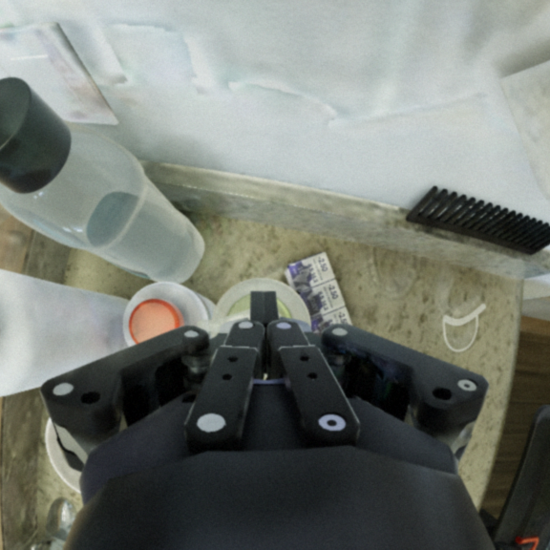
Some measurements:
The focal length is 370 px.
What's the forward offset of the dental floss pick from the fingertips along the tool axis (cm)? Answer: approximately 18.5 cm
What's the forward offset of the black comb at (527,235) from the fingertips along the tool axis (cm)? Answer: approximately 11.8 cm
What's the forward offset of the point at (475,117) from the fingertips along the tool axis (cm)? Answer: approximately 2.2 cm
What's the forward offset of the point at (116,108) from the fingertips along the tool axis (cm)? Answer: approximately 10.0 cm
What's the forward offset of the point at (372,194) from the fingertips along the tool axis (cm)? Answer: approximately 15.3 cm
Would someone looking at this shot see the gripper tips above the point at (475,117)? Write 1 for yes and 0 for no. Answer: 0
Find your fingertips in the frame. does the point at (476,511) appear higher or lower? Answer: lower
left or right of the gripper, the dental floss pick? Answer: right
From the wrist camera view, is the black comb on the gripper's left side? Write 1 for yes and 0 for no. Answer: 0
